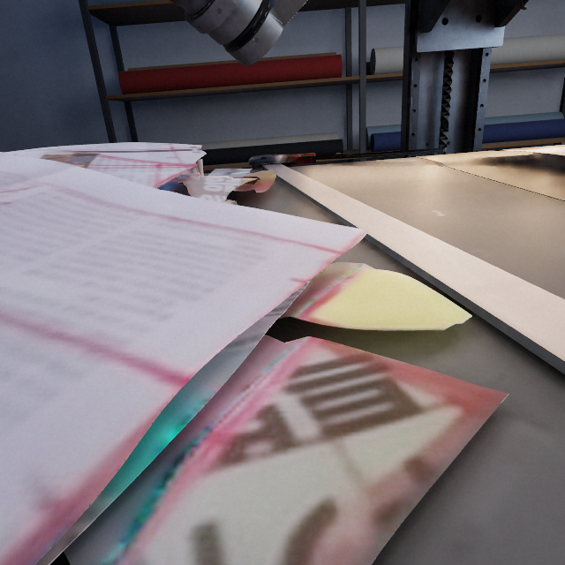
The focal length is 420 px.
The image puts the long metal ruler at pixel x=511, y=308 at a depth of 12 cm.
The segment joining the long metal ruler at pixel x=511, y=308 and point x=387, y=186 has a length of 23 cm.
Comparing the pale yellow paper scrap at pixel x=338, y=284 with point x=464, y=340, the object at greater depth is the pale yellow paper scrap at pixel x=338, y=284.
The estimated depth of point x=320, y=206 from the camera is 27 cm.
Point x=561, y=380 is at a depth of 9 cm.
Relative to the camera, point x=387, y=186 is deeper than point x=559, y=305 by 21 cm.
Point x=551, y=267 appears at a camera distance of 15 cm.
